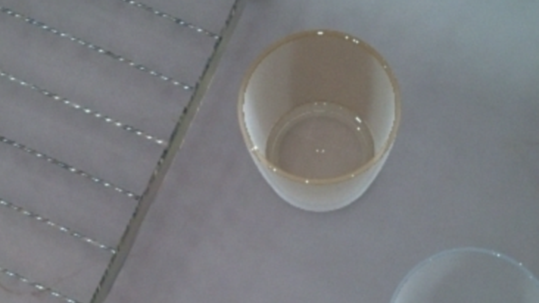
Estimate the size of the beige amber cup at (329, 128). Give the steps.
Real span ≈ 8.3 cm
Edges: (284, 37), (362, 193)
Span in pixels = √((362 - 284)² + (193 - 37)²) = 174 px
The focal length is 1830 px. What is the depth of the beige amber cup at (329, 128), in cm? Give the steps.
Distance from the camera = focal length × real span / span in pixels = 1830 × 8.3 / 174 = 87.3 cm
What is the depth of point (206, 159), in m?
0.913
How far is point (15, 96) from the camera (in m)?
0.931
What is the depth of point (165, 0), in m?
0.936
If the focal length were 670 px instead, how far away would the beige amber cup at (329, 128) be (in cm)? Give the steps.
Distance from the camera = focal length × real span / span in pixels = 670 × 8.3 / 174 = 32.0 cm
